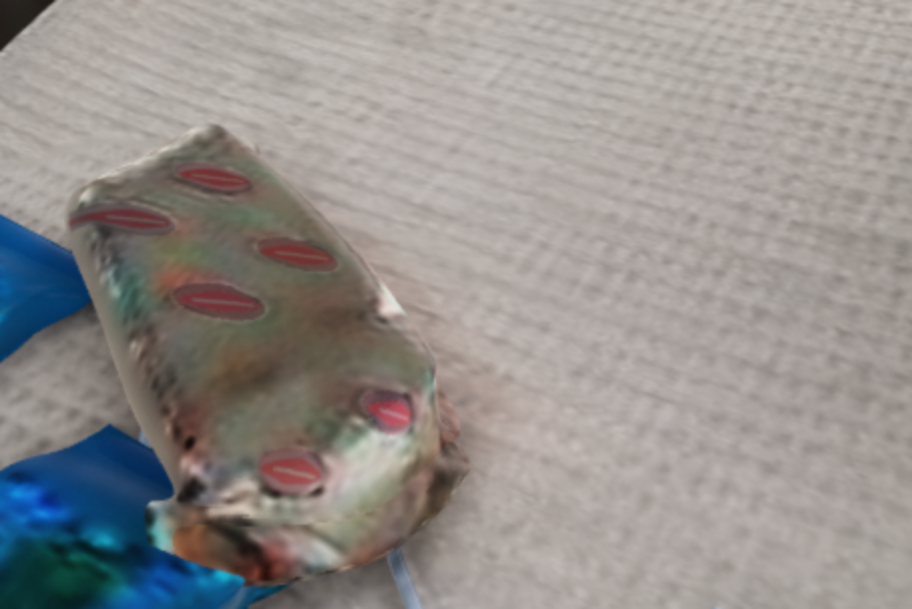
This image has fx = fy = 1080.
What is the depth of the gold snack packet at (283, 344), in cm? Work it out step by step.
Actual size: about 7.6 cm
Edge pixels: (124, 390), (403, 310)
Size in the image = sqrt((403 - 124)^2 + (390 - 310)^2) = 290 px
Distance = focal length * actual size / size in the image = 1080 * 7.6 / 290 = 28.3 cm
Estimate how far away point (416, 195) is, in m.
0.38
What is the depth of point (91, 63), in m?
0.46
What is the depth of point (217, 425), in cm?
25.9
